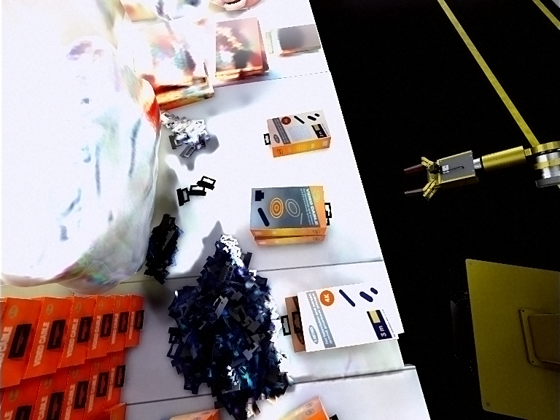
the plastic bag @ (89, 202)–the video cable box @ (301, 220) distance - 36.9 centimetres
nearer to lens (the point at (401, 241) / the video cable box @ (301, 220)) - the video cable box @ (301, 220)
lens-to-point at (74, 410) distance - 40.0 centimetres
closer: the point at (162, 30) or the plastic bag @ (89, 202) - the plastic bag @ (89, 202)
camera-to-point at (289, 300) distance - 51.2 centimetres
distance camera to the point at (434, 399) - 106.3 centimetres
the point at (124, 263) depth from viewpoint - 47.6 centimetres
